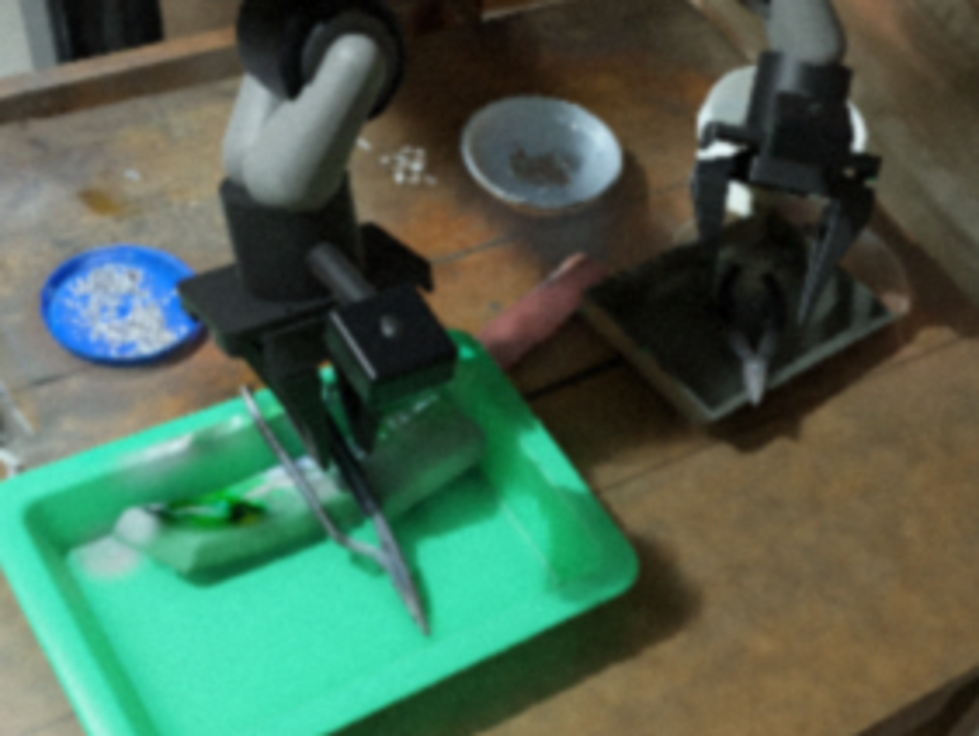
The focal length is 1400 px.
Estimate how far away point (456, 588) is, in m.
0.714
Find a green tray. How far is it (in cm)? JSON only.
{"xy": [203, 640], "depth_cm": 67.1}
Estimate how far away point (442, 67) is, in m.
0.937
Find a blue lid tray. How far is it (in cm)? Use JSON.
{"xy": [64, 321], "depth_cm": 75.9}
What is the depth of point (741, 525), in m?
0.775
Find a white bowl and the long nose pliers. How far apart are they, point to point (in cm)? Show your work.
White bowl: at (487, 123), depth: about 88.6 cm
Long nose pliers: at (345, 466), depth: about 70.1 cm
Offset across the image: about 23.3 cm
Depth offset = 88.6 - 70.1 = 18.5 cm
Distance = sqrt(offset across the image^2 + depth offset^2) = sqrt(23.3^2 + 18.5^2) = 29.8 cm
